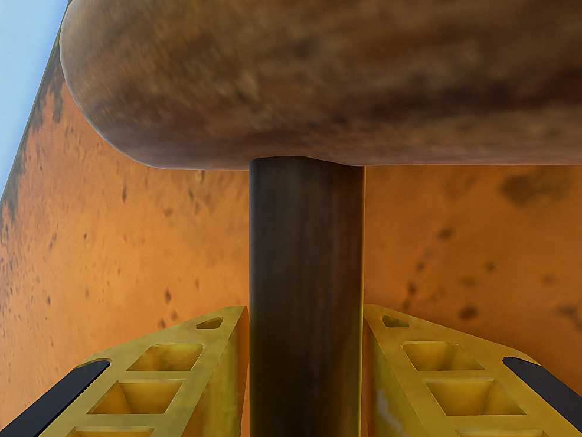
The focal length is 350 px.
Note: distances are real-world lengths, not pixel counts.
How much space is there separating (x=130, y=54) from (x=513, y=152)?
62 mm

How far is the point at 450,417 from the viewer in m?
0.048

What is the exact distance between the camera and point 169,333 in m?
0.075

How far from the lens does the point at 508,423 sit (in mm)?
47

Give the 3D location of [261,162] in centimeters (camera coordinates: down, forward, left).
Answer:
(-1.1, 7.0, 0.6)

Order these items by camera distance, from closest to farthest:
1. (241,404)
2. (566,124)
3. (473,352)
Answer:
(566,124) → (473,352) → (241,404)

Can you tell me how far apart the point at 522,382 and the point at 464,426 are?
1.6 centimetres

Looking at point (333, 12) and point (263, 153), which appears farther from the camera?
point (263, 153)

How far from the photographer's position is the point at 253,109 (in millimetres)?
55

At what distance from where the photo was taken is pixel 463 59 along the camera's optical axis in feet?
0.105

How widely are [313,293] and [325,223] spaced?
0.52 inches

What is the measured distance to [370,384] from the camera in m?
0.078

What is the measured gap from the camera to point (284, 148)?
0.062 meters

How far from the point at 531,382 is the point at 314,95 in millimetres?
55

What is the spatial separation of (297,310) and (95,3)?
7.0 cm

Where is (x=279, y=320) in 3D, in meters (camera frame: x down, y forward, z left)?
(0.020, 0.070, 0.002)

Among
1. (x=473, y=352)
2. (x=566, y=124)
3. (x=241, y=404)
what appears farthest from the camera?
(x=241, y=404)

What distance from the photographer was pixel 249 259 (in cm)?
7.6

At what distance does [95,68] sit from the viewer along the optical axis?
7.5 cm

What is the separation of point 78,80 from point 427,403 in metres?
0.099

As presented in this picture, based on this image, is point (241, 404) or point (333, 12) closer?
point (333, 12)

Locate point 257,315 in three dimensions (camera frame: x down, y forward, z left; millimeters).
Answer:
(20, 75, 7)

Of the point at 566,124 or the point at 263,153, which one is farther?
the point at 263,153
